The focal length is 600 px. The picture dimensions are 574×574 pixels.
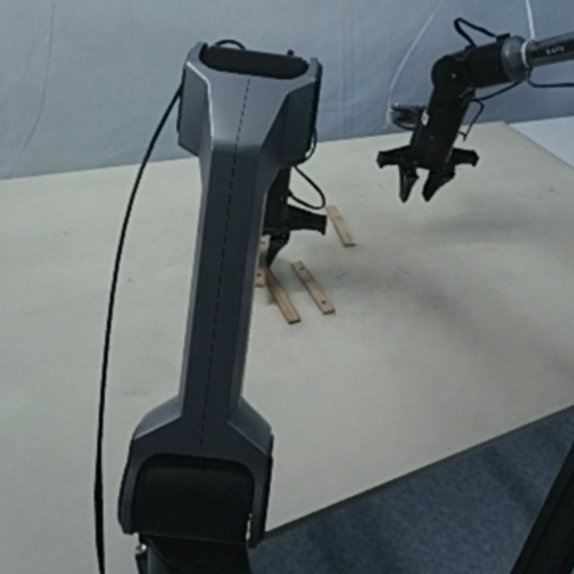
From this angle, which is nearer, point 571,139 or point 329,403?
point 329,403

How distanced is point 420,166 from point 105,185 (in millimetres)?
521

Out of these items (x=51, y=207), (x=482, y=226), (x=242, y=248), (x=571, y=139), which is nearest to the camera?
(x=242, y=248)

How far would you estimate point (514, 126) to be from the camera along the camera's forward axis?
135.7 cm

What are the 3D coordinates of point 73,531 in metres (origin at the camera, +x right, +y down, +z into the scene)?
(-0.190, 0.216, 0.585)

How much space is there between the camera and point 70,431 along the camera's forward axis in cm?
66.1

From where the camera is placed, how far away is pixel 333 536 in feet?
4.600

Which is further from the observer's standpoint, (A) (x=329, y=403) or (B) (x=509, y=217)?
(B) (x=509, y=217)

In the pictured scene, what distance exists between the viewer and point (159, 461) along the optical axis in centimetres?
42.2

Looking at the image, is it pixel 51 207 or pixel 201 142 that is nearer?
pixel 201 142

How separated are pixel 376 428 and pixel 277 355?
5.89 inches

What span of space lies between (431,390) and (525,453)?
1.015m

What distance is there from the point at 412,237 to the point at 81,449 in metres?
0.586

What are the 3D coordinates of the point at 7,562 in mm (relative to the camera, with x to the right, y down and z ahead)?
(-237, 230, 562)

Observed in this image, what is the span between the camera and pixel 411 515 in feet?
4.765

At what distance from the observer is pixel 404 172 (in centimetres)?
89.4

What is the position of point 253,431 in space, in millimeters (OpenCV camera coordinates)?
(-21, 94, 417)

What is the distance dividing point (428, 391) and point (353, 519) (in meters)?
0.797

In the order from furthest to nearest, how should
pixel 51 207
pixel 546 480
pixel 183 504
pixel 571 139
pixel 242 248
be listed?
pixel 546 480
pixel 571 139
pixel 51 207
pixel 183 504
pixel 242 248

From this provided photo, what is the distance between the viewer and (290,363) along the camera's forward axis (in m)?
0.757

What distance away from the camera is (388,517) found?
1.445 m

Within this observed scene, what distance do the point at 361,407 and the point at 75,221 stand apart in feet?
1.702

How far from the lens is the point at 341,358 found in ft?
2.526
